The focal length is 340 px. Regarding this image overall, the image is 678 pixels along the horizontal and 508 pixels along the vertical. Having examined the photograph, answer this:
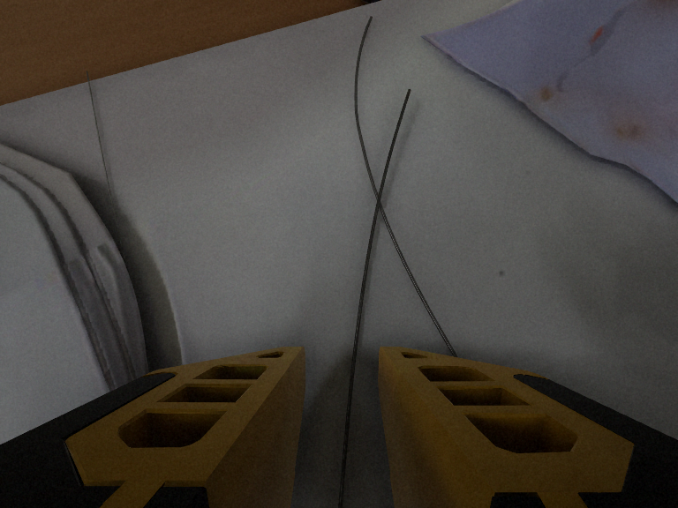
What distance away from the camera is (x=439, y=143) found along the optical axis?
13.2 cm

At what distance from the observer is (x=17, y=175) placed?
0.117 metres

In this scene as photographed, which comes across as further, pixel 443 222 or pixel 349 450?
pixel 443 222

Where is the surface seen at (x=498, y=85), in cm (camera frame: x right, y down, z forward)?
(6.4, -6.8, 13.7)

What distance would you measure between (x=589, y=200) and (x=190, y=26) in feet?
0.634

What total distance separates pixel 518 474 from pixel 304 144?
12.4 centimetres

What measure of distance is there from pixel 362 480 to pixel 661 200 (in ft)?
0.456

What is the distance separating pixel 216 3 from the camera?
0.565 feet

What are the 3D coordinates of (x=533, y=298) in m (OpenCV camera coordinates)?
(0.063, 0.014, 0.110)

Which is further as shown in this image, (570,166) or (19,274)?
(570,166)

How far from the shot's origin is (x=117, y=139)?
0.444 feet

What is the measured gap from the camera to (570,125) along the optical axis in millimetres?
129

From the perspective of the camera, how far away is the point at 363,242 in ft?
0.386

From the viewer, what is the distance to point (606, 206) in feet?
0.397

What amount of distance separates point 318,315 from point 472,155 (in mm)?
84

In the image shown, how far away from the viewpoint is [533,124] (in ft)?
0.440

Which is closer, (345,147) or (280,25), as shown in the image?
(345,147)
